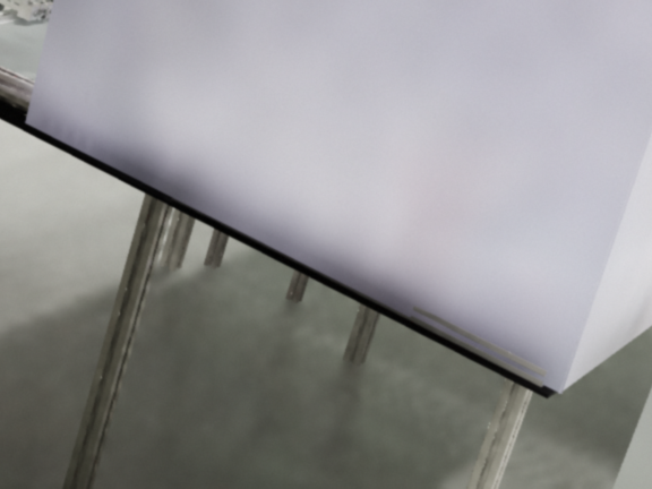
Point [222, 377] has a depth from the camera of 4.89 meters.
The camera sees point [480, 155] at a depth of 3.60 meters.
The distance from the camera to point [214, 32] is 3.76 meters.
The actual distance between point [222, 488] and point [118, 382] is close to 0.46 meters.
